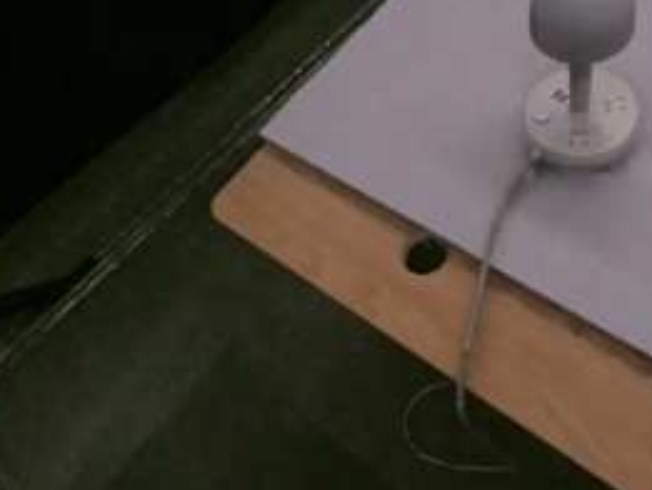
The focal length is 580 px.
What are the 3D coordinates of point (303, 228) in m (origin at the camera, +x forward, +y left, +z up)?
(0.650, 0.020, 0.018)

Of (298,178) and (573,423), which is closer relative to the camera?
(573,423)

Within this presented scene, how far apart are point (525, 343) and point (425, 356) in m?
0.092

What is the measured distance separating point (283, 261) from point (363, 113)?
0.186 m

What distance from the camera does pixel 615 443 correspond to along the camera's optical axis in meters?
0.438

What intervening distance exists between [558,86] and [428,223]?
0.196 metres

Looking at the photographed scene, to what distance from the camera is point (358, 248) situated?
61.3 centimetres

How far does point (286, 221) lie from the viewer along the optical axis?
66.3 cm

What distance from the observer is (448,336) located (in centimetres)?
53.4

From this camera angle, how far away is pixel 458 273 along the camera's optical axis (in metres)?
0.558

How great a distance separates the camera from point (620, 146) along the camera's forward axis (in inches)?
19.60

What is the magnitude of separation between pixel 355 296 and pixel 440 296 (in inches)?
3.37

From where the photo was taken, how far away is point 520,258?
1.691 ft

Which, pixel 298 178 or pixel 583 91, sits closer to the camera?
pixel 583 91

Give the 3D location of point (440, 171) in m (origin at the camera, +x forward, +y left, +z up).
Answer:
(0.592, -0.118, 0.076)

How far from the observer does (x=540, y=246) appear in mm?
513

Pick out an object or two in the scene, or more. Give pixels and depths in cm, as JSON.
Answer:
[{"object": "white table lamp", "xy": [583, 23], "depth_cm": 39.1}]
